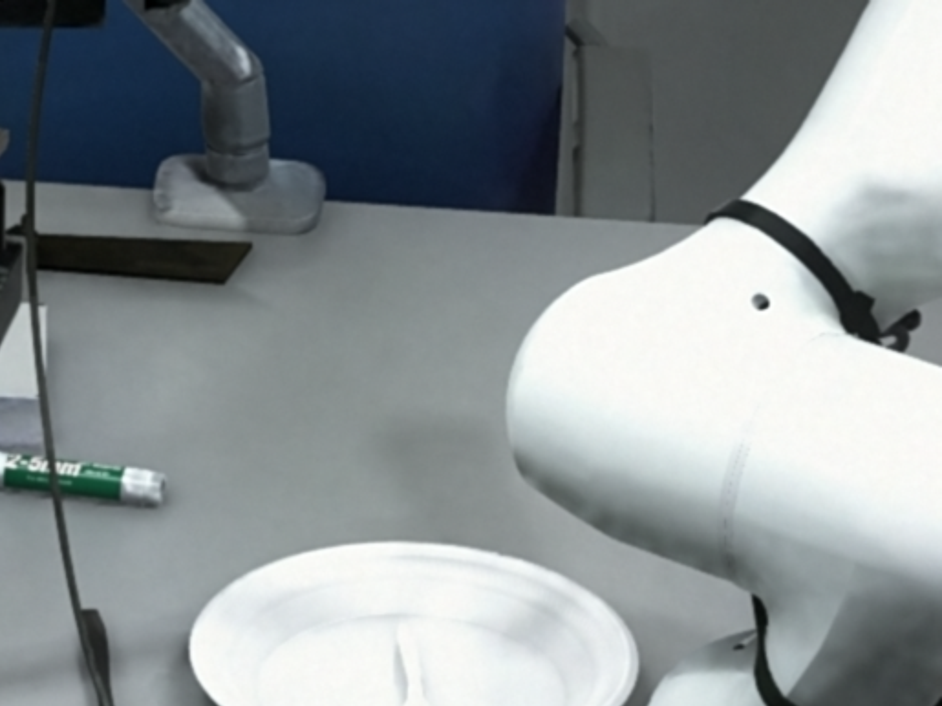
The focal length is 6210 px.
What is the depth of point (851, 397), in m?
2.438
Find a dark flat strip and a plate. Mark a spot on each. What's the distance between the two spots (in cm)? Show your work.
Dark flat strip: pixel (64, 256), depth ≈ 358.8 cm
Plate: pixel (337, 675), depth ≈ 319.4 cm
Difference across the image ≈ 27.9 cm
Depth difference = 358.8 - 319.4 = 39.4 cm
Straight-line distance = √(difference across the image² + depth difference²) = √(27.9² + 39.4²) = 48.3 cm
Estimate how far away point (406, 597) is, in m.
3.248
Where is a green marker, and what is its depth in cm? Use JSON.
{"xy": [88, 476], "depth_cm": 334.4}
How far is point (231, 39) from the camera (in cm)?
361.3
